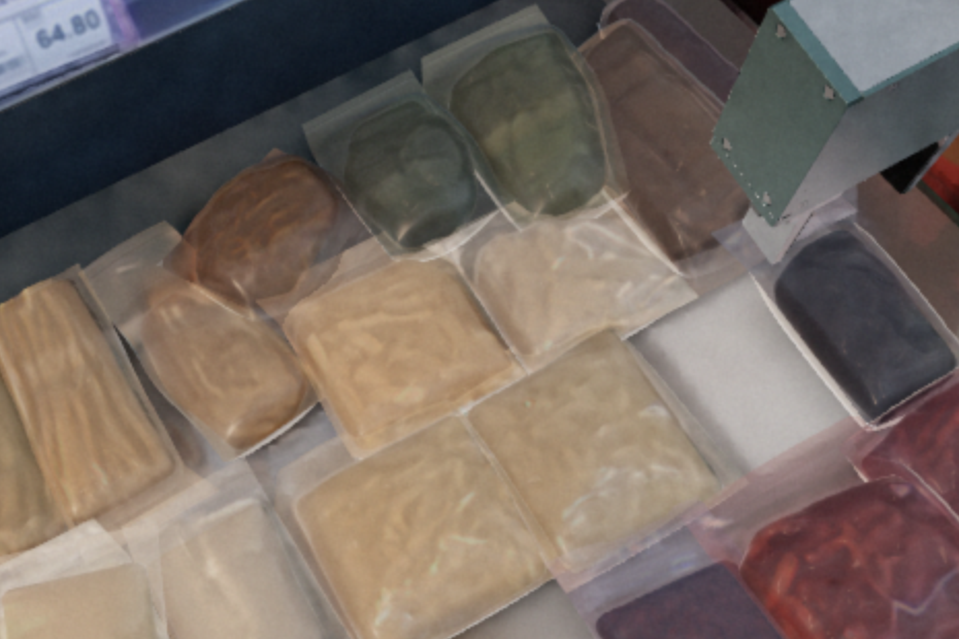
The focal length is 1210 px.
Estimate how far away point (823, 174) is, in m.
0.432
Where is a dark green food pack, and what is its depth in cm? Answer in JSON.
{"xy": [425, 157], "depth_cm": 76.2}
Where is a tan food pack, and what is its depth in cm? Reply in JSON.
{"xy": [425, 324], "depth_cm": 71.6}
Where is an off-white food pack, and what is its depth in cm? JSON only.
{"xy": [281, 631], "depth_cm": 64.2}
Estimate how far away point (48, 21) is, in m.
0.462
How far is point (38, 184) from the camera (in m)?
0.848
